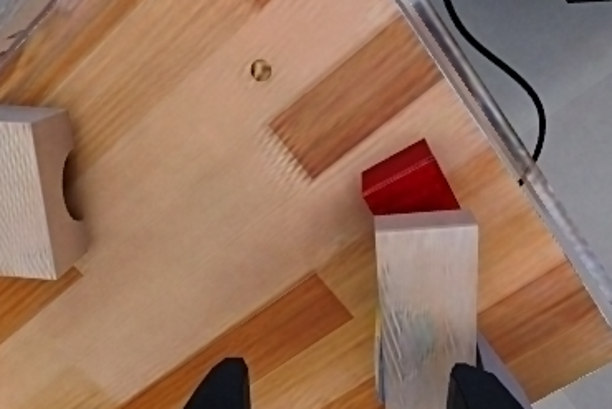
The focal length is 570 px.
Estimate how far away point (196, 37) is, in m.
0.210
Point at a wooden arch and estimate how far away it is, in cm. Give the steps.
Position in the image: (15, 212)
Endpoints: (8, 106), (33, 277)
Size in the image = √((33 - 8)² + (277 - 106)²) = 173 px
Actual size ≈ 6.5 cm
Distance from the camera = focal length × actual size / size in the image = 570 × 6.5 / 173 = 21.4 cm
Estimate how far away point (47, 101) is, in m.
0.224
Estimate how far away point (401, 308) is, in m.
0.169
